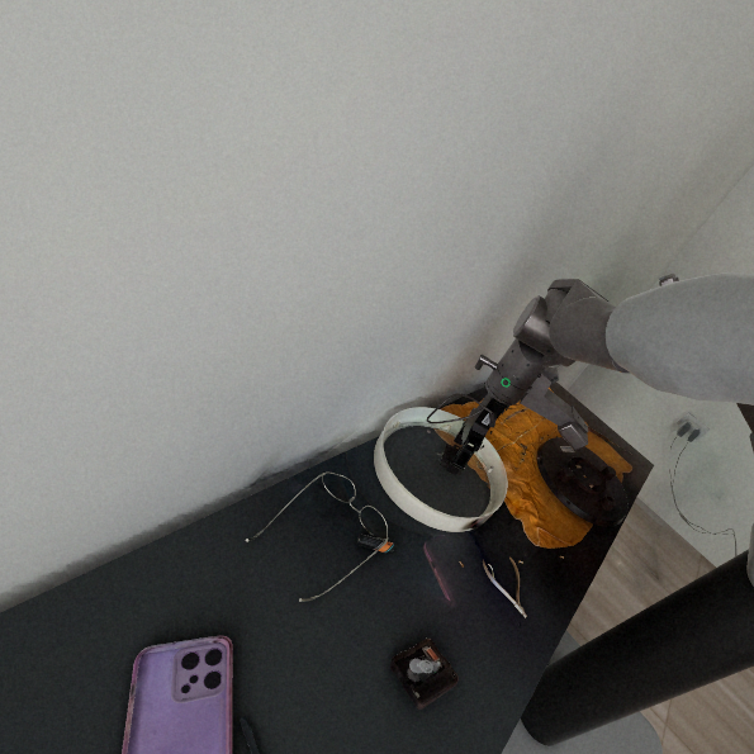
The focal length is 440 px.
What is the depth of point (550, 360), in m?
0.569
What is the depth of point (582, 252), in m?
0.905
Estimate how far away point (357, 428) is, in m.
0.691
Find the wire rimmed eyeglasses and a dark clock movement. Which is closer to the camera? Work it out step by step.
Wire rimmed eyeglasses: at (349, 491), depth: about 56.9 cm
Dark clock movement: at (434, 681), depth: about 45.9 cm
Depths: 45.9 < 56.9
Closer to the camera: dark clock movement
